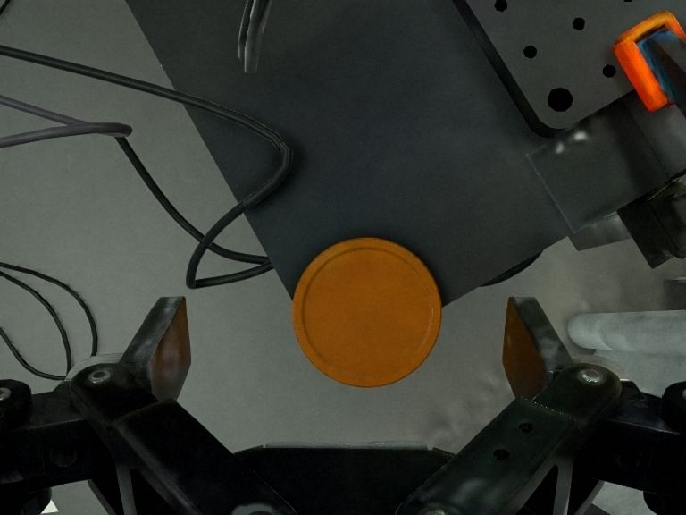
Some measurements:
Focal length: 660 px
Q1. Please report the distance between the lens and the round orange lid at (382, 291).
A1. The round orange lid at (382, 291) appears at a camera distance of 30 centimeters.

Q2. how far away is the spot at (407, 320) from the camera in this shot
A2. The camera is separated from the spot at (407, 320) by 30 centimeters.

Q3. which of the spot at (29, 251) and the spot at (485, 223) does the camera see from farther away
A3. Looking at the spot at (29, 251) and the spot at (485, 223), the one further back is the spot at (29, 251).

Q4. What's the straight distance from the spot at (373, 277) over to the spot at (29, 251)?
A4. The spot at (373, 277) and the spot at (29, 251) sit about 105 centimeters from each other.

